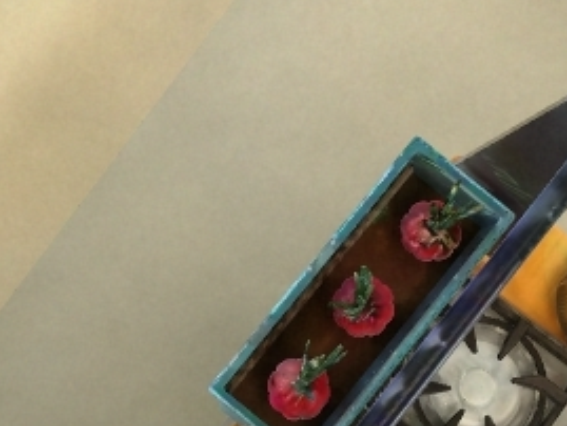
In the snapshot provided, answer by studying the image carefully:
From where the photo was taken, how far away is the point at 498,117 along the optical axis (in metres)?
2.955

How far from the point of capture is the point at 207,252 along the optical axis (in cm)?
287.7

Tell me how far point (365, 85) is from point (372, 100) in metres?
0.017

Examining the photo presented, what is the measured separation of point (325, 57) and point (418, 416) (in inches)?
29.56

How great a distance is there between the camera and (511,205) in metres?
2.174

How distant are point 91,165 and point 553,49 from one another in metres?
0.517

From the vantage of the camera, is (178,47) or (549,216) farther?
(178,47)

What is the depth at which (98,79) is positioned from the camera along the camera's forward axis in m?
2.891

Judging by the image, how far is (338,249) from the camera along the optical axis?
2.163 m

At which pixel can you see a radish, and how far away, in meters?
[433, 241], 2.144 meters

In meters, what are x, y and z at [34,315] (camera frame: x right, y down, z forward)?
(-0.257, 0.106, 2.836)

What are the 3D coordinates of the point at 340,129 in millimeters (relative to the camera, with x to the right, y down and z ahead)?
(60, -88, 2924)

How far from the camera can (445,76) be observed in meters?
2.953

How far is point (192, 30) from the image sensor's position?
2.917 metres

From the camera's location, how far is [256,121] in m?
2.911

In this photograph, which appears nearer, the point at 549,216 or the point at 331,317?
the point at 549,216

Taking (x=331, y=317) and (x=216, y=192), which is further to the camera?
(x=216, y=192)

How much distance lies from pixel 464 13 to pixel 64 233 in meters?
0.496
